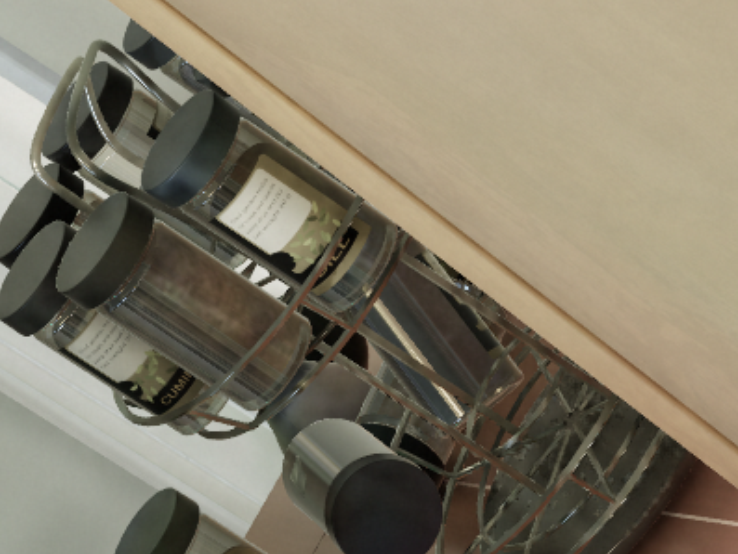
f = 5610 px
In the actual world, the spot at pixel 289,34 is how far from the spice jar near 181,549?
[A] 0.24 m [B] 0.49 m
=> [B]
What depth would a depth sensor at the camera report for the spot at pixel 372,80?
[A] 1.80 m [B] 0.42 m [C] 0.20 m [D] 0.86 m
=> [A]
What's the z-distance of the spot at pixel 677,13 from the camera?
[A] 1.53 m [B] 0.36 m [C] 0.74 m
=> [A]
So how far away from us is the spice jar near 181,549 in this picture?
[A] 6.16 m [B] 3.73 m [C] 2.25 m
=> [C]
